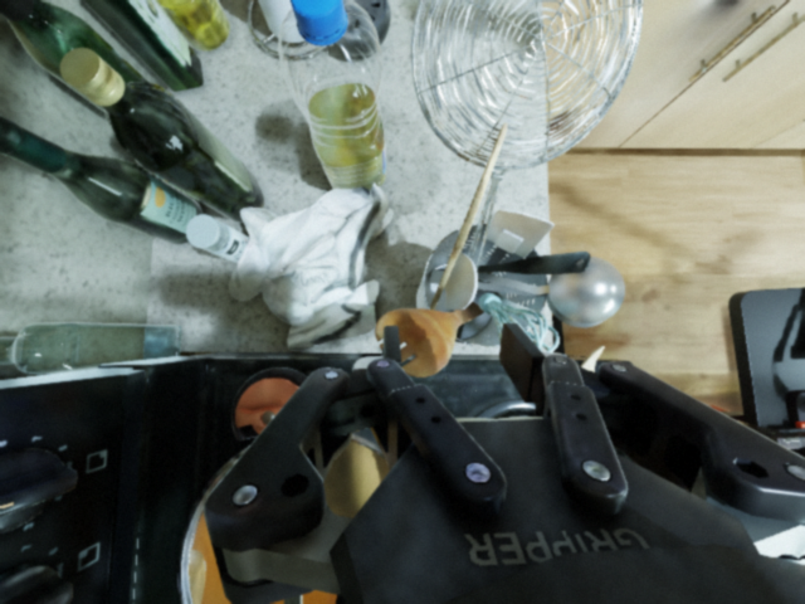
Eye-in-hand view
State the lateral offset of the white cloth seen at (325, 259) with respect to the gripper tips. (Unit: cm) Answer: 11.6 cm left
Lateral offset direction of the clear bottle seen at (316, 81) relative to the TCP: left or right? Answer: left
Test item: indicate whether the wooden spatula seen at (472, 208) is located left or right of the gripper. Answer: right
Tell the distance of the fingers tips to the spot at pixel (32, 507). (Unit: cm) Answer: 30.6 cm
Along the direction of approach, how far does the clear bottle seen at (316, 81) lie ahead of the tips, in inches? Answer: 6.7 in
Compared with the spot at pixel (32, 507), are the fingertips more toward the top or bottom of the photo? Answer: top
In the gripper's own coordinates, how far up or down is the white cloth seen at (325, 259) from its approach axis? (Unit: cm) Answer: 2.0 cm down
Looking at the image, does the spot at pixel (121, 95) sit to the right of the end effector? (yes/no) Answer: no
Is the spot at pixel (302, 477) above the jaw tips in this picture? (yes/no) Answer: no
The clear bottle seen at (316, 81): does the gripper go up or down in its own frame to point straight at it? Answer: up
